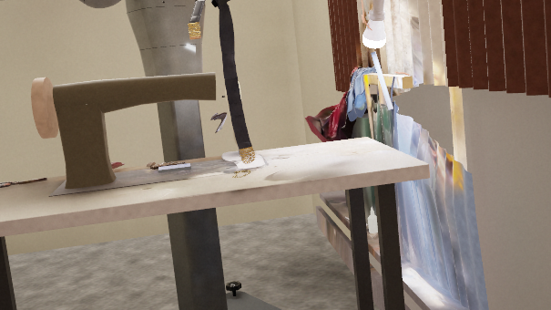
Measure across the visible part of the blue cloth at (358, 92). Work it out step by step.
Real span: about 18.2 cm
Opposite edges: (350, 121), (366, 67)
Span in the image = sqrt((366 - 350)^2 + (121 - 67)^2) = 56 px
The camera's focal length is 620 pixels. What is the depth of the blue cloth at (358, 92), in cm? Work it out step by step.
Depth = focal length * real span / span in the image = 620 * 18.2 / 56 = 201.5 cm
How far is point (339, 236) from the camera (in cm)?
224.6
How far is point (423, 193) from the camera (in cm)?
151.4
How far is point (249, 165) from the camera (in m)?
1.511
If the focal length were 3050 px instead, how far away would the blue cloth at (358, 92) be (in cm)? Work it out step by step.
Depth = focal length * real span / span in the image = 3050 * 18.2 / 56 = 991.2 cm
